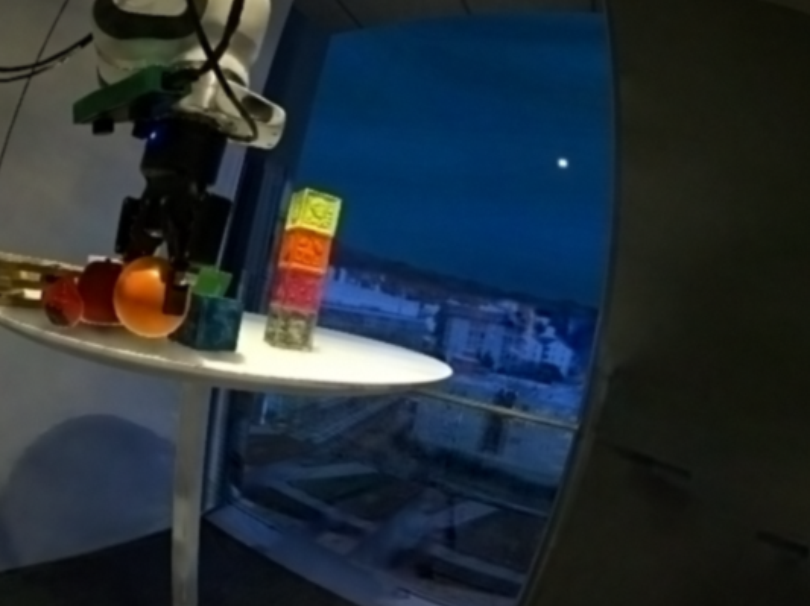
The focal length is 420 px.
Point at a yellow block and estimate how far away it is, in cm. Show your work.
Location: (322, 217)
Opposite edges: (310, 230), (317, 192)
Size in pixels = sqrt((317 - 310)^2 + (230 - 192)^2) = 39 px
Real size: about 5.3 cm
Distance = focal length * real size / size in pixels = 420 * 5.3 / 39 = 57.1 cm
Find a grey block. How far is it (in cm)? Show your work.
Location: (287, 330)
Opposite edges: (286, 349), (293, 308)
Size in pixels = sqrt((293 - 286)^2 + (349 - 308)^2) = 42 px
Real size: about 5.5 cm
Distance = focal length * real size / size in pixels = 420 * 5.5 / 42 = 55.0 cm
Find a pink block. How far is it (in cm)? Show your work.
Location: (289, 295)
Opposite edges: (294, 308), (301, 270)
Size in pixels = sqrt((301 - 294)^2 + (308 - 270)^2) = 39 px
Real size: about 5.0 cm
Distance = focal length * real size / size in pixels = 420 * 5.0 / 39 = 53.8 cm
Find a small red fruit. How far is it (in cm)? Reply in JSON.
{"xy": [69, 309], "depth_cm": 31.7}
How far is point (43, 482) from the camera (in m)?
1.077
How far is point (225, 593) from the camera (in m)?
1.266
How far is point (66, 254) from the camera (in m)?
1.102
